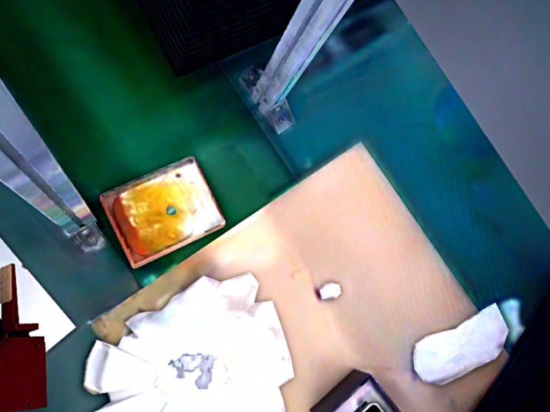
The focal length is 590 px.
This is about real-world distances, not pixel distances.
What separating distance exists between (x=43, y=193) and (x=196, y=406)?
0.42 m

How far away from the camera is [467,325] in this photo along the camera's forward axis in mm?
988

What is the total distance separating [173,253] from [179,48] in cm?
30.8

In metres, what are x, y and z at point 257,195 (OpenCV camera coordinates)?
(-0.027, -0.017, 0.964)

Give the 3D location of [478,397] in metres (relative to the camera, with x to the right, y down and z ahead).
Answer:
(0.341, 0.320, 0.987)

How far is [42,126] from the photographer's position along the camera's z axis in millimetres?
910

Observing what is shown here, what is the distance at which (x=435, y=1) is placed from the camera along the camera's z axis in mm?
1996

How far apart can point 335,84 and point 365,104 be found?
6.4 cm

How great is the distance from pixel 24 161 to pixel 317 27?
1.152 ft

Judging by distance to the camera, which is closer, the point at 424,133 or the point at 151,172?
the point at 151,172

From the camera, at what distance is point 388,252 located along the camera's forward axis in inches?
38.97

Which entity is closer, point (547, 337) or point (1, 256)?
point (1, 256)

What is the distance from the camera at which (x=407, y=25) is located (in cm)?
106.3

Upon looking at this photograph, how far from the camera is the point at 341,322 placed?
0.96 meters

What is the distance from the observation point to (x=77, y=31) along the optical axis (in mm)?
941

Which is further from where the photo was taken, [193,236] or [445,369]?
[445,369]

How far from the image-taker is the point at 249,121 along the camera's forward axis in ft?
3.21
